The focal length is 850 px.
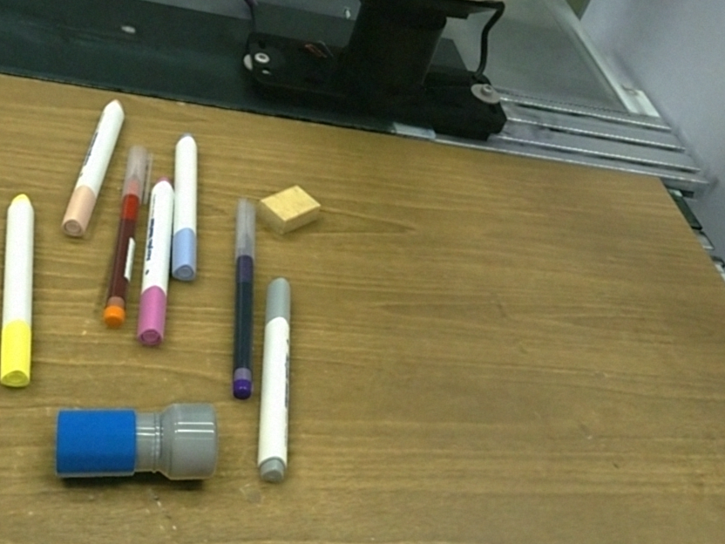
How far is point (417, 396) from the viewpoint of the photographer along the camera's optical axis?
447 mm

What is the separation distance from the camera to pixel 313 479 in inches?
15.33

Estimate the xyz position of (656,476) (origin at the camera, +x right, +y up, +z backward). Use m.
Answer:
(0.158, -0.110, -0.457)

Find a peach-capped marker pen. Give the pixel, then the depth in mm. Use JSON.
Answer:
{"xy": [98, 166], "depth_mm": 487}

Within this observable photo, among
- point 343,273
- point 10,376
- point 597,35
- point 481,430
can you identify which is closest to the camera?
point 10,376

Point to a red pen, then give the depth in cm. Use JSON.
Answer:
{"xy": [123, 234], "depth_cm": 45.6}

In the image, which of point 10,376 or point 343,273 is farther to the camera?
point 343,273

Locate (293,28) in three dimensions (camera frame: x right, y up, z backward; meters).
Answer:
(-0.055, 0.194, -0.686)

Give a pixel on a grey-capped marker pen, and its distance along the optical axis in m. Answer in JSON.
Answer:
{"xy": [277, 384], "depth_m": 0.407}

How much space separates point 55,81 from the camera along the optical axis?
55.9 cm

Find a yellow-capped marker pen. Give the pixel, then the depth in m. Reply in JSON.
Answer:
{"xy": [15, 252], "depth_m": 0.420}

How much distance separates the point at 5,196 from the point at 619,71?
24.93 inches

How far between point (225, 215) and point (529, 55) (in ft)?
1.350

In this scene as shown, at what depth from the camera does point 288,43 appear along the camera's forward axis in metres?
0.649

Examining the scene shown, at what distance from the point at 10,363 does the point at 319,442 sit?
0.145 m

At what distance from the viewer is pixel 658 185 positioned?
0.693 meters

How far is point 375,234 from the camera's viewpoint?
0.537m

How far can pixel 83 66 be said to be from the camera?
57.0 cm

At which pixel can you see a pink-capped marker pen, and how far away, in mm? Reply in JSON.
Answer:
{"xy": [161, 227], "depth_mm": 463}

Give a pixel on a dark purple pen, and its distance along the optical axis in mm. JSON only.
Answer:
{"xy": [246, 323], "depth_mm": 434}

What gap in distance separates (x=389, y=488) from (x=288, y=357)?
88 mm

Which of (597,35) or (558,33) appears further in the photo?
(597,35)

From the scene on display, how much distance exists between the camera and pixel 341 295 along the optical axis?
0.487 meters
